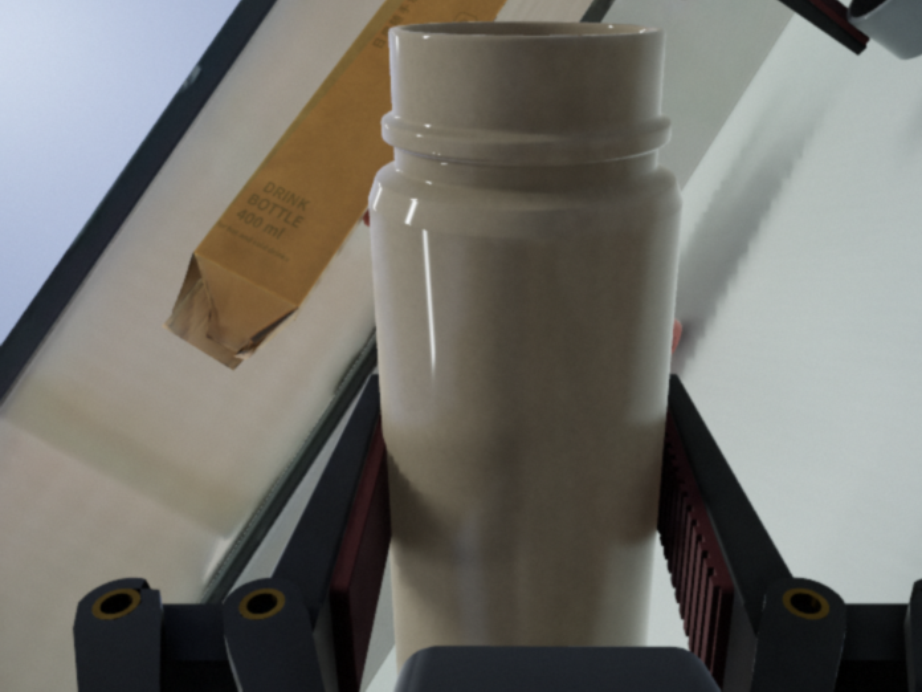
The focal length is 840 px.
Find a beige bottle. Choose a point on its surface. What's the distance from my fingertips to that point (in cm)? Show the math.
Where the fingertips would meet: at (523, 417), depth ≈ 19.4 cm
Beige bottle: at (523, 135), depth ≈ 12.6 cm
Ahead = object depth − fingertip depth = 12.6 − 19.4 = -6.8 cm
Right of the fingertips ≈ -0.1 cm
Down from the fingertips ≈ -5.1 cm
Total distance = √(ahead² + right² + down²) = √((-6.8)² + (-0.1)² + (-5.1)²) = 8.5 cm
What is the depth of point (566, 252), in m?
0.129
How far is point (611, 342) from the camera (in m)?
0.138
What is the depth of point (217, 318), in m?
0.426
